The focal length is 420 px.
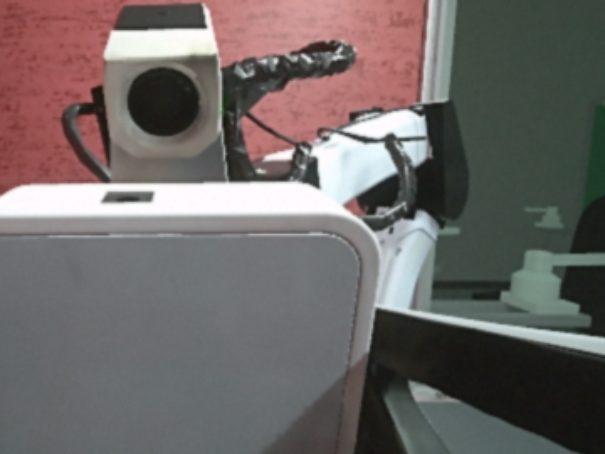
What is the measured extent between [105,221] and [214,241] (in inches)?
0.65

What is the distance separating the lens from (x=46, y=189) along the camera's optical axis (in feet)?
0.219

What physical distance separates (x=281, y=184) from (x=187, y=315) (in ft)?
0.104

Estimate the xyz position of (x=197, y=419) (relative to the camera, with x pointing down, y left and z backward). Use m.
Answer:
(0.034, 0.019, -0.070)

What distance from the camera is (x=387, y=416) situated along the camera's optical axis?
7.9cm

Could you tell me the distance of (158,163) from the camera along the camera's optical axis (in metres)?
0.137

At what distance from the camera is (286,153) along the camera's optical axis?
340 millimetres

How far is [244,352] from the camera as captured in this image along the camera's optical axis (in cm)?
6.9

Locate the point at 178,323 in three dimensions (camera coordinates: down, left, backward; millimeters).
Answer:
(16, 20, -64)

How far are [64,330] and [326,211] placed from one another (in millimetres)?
45

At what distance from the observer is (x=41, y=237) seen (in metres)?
0.054

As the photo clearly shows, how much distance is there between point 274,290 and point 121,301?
0.079 feet

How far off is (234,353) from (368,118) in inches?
15.14

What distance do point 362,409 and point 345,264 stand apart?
0.114ft

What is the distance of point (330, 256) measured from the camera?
0.222 feet

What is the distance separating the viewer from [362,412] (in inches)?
3.41

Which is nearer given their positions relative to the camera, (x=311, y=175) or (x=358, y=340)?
(x=358, y=340)

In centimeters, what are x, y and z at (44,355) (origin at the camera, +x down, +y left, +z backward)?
(2.1, 4.2, -5.9)

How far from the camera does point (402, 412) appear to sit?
82 millimetres
